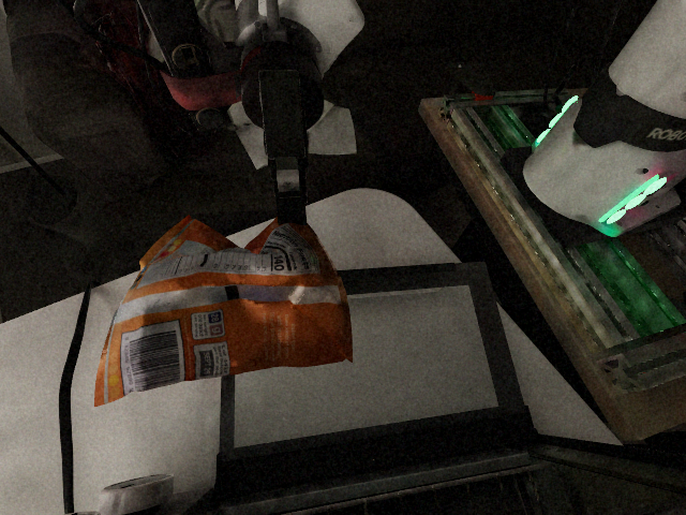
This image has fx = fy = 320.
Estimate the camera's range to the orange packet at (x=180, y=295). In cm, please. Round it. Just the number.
19
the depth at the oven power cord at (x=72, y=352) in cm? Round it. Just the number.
28
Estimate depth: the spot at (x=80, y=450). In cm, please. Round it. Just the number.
28
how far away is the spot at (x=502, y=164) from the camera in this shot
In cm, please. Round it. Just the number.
48
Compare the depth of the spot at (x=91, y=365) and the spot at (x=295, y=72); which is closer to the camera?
spot at (x=295, y=72)
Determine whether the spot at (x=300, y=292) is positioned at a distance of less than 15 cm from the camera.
No.
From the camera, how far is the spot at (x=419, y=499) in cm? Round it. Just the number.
26
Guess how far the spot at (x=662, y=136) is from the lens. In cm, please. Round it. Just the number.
30
